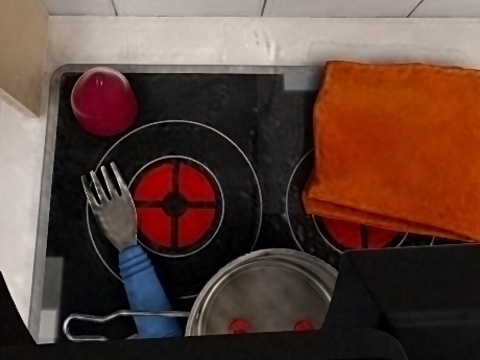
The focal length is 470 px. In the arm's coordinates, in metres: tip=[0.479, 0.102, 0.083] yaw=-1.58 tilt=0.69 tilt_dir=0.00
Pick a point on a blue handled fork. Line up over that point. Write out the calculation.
Blue handled fork: pixel (115, 219)
Where the gripper would land: (191, 299)
Error right in the image ~ -0.043 m
Error up in the image ~ 0.048 m
Image right, in the arm's axes = (cos(yaw), sin(yaw)) = (cos(-1.58), sin(-1.58)) = (-0.009, -1.000)
Image up, in the arm's axes = (-sin(yaw), cos(yaw)) = (1.000, -0.009)
Move = error right * image right + error up * image up = -0.043 * (-0.009, -1.000) + 0.048 * (1.000, -0.009) = (0.048, 0.043) m
Target = tip + move = (0.479, 0.102) + (0.048, 0.043) = (0.527, 0.145) m
Distance to move = sqrt(0.048**2 + 0.043**2) = 0.064 m
Lined up already (within 0.02 m)? 0.064 >= 0.02, so no
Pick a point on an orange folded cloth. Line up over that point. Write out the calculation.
Orange folded cloth: pixel (397, 139)
Where the gripper would land: (191, 299)
Error right in the image ~ 0.131 m
Error up in the image ~ 0.086 m
Image right, in the arm's axes = (cos(yaw), sin(yaw)) = (cos(-1.58), sin(-1.58)) = (-0.009, -1.000)
Image up, in the arm's axes = (-sin(yaw), cos(yaw)) = (1.000, -0.009)
Move = error right * image right + error up * image up = 0.131 * (-0.009, -1.000) + 0.086 * (1.000, -0.009) = (0.085, -0.132) m
Target = tip + move = (0.479, 0.102) + (0.085, -0.132) = (0.564, -0.030) m
Distance to move = sqrt(0.085**2 + (-0.132)**2) = 0.157 m
Lined up already (within 0.02 m)? 0.157 >= 0.02, so no
